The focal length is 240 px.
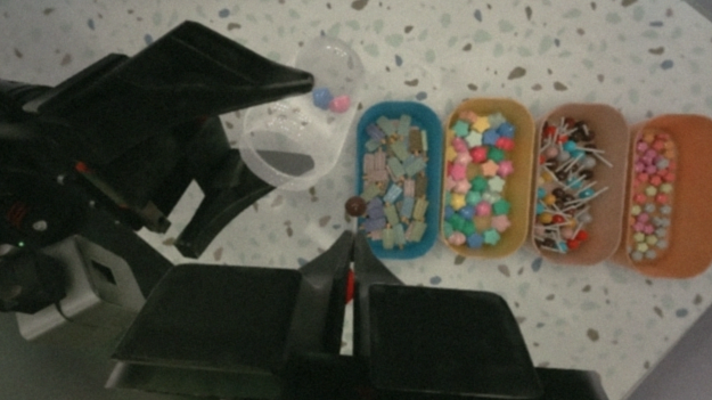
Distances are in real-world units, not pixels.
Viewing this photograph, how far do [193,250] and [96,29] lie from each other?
414 millimetres

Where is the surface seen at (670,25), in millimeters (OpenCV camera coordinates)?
(403, -223, 316)

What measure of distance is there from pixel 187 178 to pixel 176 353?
18.3cm

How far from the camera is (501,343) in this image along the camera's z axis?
29 mm

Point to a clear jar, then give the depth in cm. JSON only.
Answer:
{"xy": [320, 128], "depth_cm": 15.5}

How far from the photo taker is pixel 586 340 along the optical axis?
13.12 inches

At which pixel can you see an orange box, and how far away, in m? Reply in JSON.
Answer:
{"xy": [687, 250], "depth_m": 0.304}

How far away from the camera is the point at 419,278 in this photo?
33.8 cm

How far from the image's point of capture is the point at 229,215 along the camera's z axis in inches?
7.46

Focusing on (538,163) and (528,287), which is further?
(528,287)

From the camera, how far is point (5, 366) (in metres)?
0.357

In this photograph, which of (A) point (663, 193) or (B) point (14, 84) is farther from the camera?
(A) point (663, 193)

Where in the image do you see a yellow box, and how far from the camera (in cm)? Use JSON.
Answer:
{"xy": [514, 238], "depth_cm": 30.2}

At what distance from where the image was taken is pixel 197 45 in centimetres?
15.0

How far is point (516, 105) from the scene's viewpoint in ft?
0.938

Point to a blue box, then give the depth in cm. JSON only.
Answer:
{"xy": [432, 130], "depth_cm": 31.1}

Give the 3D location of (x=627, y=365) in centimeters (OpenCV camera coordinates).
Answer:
(37.1, 22.6, 33.3)

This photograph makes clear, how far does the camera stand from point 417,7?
0.325 m

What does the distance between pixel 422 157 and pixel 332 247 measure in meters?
0.247

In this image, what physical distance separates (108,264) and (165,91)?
9.4 centimetres

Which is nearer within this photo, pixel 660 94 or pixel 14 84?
pixel 14 84

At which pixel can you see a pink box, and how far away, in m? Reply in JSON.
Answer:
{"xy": [604, 246], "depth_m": 0.296}
